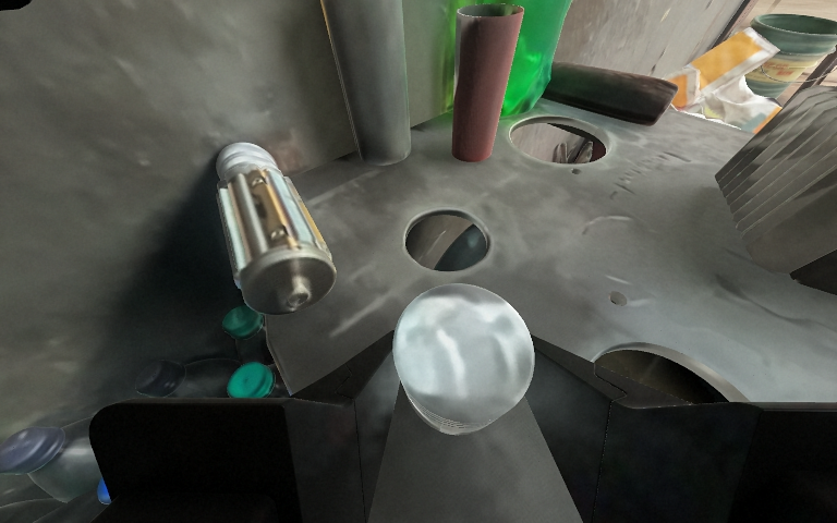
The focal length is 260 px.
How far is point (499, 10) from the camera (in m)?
0.184
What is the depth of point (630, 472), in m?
0.049
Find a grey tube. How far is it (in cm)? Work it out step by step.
Location: (381, 95)
Opposite edges: (341, 83), (406, 79)
Size in the image = √((406 - 341)² + (83 - 79)²) = 65 px
Actual size ≈ 5.1 cm
Distance = focal length · actual size / size in the image = 260 · 5.1 / 65 = 20.4 cm
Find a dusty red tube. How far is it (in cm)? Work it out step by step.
Location: (481, 97)
Opposite edges: (454, 75), (506, 87)
Size in the image = √((506 - 454)² + (87 - 75)²) = 53 px
Actual size ≈ 4.1 cm
Distance = focal length · actual size / size in the image = 260 · 4.1 / 53 = 20.1 cm
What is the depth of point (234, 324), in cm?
24.2
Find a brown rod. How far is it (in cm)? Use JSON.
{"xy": [609, 93], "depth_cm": 26.8}
